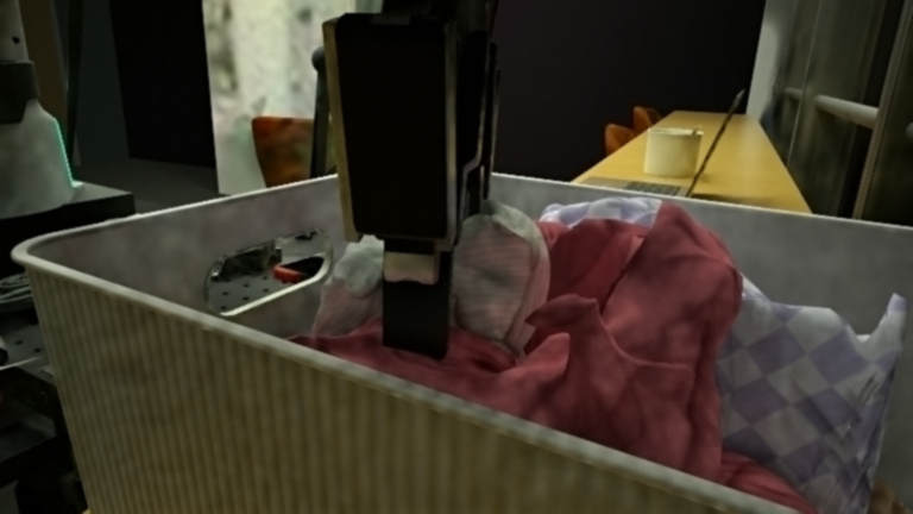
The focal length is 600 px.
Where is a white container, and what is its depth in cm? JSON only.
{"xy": [680, 162], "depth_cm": 138.7}
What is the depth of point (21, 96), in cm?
56.8
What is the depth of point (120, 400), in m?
0.23
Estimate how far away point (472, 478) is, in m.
0.15
